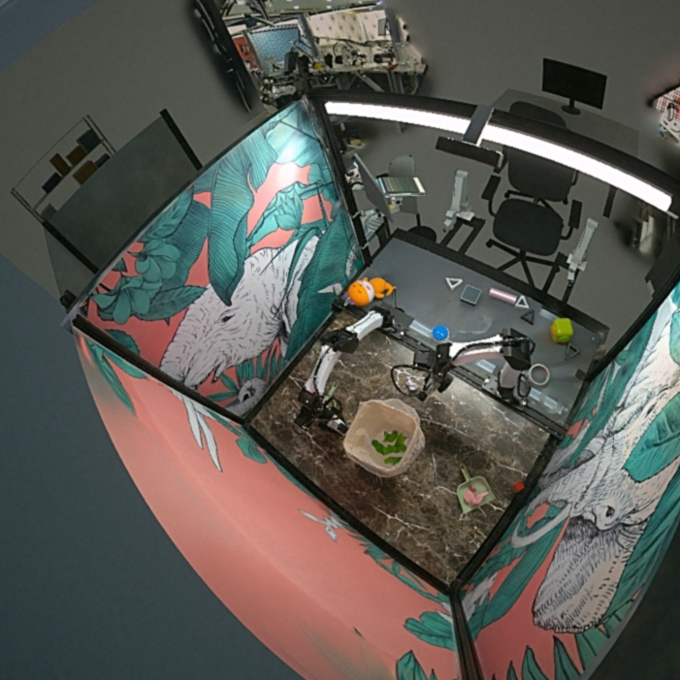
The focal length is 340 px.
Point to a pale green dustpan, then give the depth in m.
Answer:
(477,481), 1.126 m

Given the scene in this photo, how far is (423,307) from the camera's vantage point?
5.036ft

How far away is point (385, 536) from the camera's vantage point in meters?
1.117

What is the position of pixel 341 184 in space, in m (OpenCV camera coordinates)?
(0.009, -0.630, 1.280)

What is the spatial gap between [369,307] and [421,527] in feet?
3.288

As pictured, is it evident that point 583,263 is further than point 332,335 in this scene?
Yes

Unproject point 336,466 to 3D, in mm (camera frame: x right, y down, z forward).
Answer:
(-15, 508, 1302)

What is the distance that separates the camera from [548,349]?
50.18 inches

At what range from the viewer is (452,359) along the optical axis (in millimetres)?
993

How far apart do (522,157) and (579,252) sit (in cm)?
102.2

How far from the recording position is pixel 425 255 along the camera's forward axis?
167.6 cm

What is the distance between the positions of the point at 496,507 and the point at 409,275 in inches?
44.63

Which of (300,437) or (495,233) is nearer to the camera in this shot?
(300,437)

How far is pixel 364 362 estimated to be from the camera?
1.490 meters

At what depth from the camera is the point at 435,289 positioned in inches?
61.63

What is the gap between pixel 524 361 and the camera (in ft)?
2.885

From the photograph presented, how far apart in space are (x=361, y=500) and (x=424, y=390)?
1.627 feet

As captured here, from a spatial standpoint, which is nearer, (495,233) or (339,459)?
(339,459)
